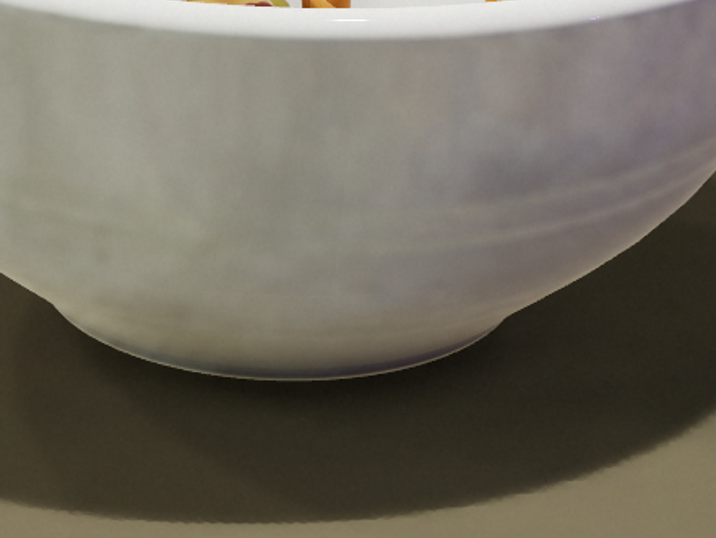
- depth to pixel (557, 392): 0.57 m
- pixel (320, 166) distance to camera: 0.51 m
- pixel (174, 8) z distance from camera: 0.50 m
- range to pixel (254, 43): 0.50 m
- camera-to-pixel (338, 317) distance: 0.54 m
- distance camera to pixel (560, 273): 0.55 m
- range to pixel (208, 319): 0.54 m
